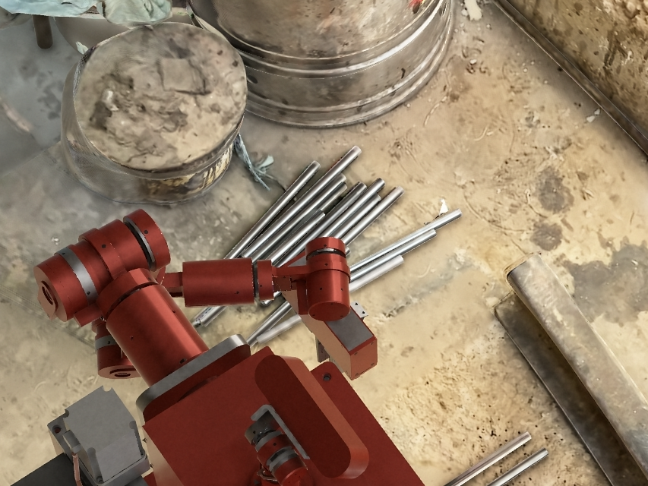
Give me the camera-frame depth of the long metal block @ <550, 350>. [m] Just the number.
4.2
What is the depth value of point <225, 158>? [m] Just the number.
4.3
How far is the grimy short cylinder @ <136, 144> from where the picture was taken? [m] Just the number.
4.2
